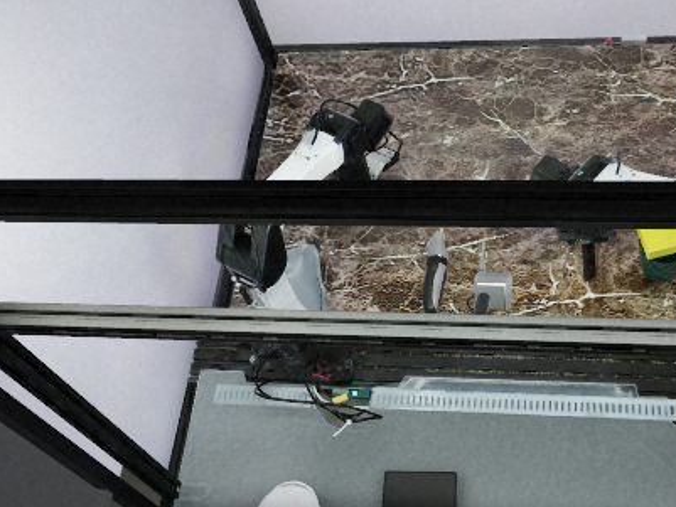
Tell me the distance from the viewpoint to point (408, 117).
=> About 2.12 m.
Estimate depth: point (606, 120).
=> About 2.02 m.
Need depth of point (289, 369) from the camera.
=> About 1.84 m.
